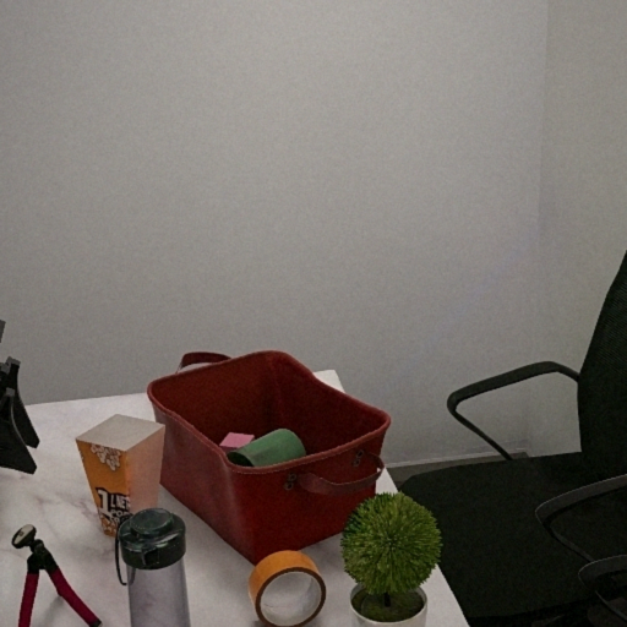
depth of the green plant near (388,554)
A: 1.21 metres
B: 2.62 metres
=> A
Give the depth of pixel (3,71) relative to the camera.
A: 21.87 metres
B: 2.54 metres
C: 5.21 metres
D: 10.67 metres
=> B
Does pixel (500,393) appear deeper in the image than the clear container near (153,546)?
A: Yes
B: No
=> A
So how far away from us is pixel (327,582) in this picture?
A: 0.86 metres
B: 0.51 metres
C: 2.49 metres
D: 1.46 metres
=> D
Would you say pixel (560,621) or the orange tape roll near (312,603) is farther from the camera?
A: pixel (560,621)
B: the orange tape roll near (312,603)
=> A
